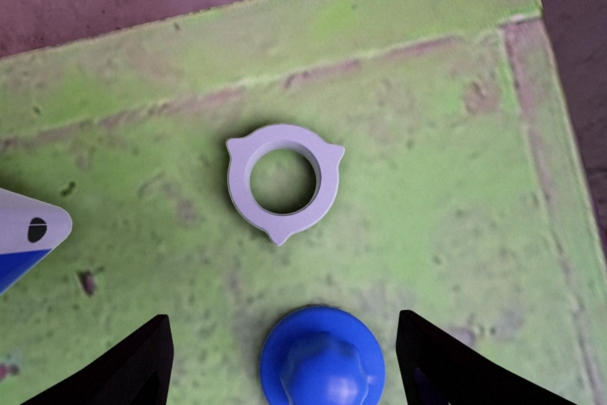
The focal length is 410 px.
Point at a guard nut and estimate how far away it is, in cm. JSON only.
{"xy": [277, 139], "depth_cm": 17.7}
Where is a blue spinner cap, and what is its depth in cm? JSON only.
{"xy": [331, 375], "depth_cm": 15.9}
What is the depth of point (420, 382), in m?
0.099
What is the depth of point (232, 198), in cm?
17.7
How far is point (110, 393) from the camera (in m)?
0.075
